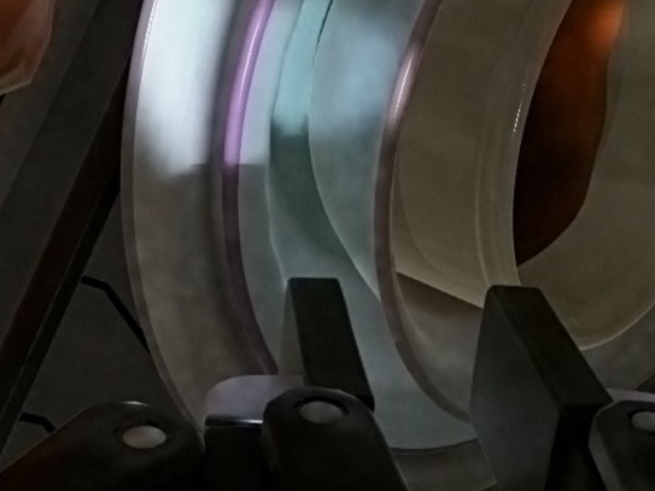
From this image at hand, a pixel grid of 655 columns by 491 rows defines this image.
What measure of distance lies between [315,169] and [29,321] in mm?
72

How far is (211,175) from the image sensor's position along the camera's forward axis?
24.1 centimetres

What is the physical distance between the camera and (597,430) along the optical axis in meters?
0.129

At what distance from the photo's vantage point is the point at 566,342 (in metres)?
0.154

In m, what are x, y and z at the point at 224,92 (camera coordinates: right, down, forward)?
(-0.022, -0.032, 0.252)

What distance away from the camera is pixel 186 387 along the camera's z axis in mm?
252

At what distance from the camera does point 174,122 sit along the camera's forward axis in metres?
0.224

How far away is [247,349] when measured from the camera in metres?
0.263

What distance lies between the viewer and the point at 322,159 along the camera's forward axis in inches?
10.25

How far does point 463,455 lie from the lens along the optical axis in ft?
1.072

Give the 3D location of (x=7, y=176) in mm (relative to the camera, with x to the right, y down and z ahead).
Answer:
(-72, -16, 266)

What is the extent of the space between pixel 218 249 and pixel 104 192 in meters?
0.027

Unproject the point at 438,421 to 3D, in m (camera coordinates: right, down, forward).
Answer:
(0.028, 0.045, 0.309)

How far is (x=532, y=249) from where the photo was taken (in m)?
0.306
